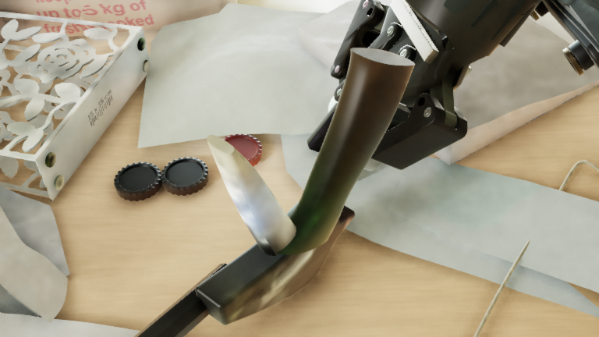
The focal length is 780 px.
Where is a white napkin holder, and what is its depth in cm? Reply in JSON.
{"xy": [94, 108], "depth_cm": 55.0}
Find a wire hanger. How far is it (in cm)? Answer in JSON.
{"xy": [522, 250], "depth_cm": 46.3}
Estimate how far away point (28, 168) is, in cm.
54.9
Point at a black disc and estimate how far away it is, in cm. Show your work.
Pixel: (149, 179)
Edge pixels: (114, 184), (161, 178)
Span in the image = sqrt((161 - 114)**2 + (184 - 178)**2) = 47 px
Real span ~ 3.1 cm
Distance from the camera = focal length * real span / span in the image = 780 * 3.1 / 47 = 51.4 cm
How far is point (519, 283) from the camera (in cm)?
45.0
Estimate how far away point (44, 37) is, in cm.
59.9
